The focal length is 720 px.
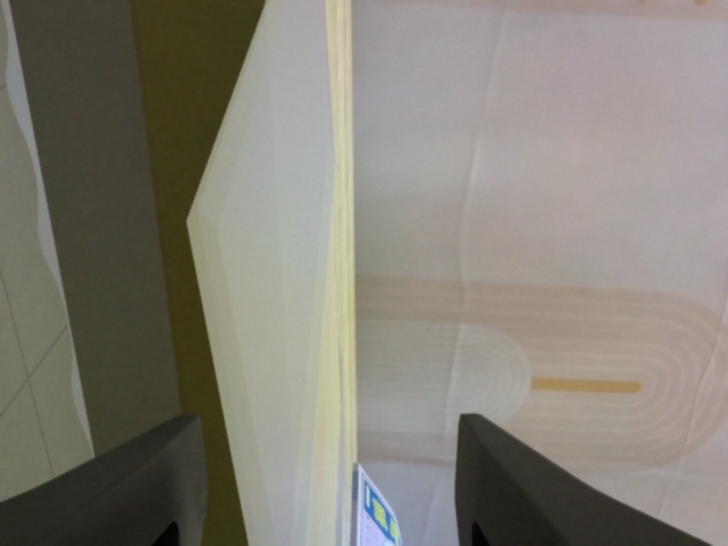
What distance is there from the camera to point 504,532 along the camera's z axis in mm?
69

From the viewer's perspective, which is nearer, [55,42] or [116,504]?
[116,504]

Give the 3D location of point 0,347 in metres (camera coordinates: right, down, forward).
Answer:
(-0.743, 0.152, 1.477)

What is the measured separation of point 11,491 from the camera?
152.1cm

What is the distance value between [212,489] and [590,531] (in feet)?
0.438

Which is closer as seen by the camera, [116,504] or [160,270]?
[116,504]

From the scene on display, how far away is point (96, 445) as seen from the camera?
0.709 ft

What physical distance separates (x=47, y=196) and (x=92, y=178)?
0.013 m

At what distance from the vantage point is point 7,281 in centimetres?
150.5

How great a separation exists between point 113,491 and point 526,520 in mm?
37

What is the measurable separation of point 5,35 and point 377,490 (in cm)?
130.7

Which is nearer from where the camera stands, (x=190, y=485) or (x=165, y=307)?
(x=190, y=485)

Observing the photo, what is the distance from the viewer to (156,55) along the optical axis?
0.436ft

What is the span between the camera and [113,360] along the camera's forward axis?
204 mm

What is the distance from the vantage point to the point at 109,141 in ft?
0.590

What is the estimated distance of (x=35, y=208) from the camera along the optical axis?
64.33 inches

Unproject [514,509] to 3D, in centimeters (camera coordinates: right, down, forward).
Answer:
(1.4, 2.1, 6.5)
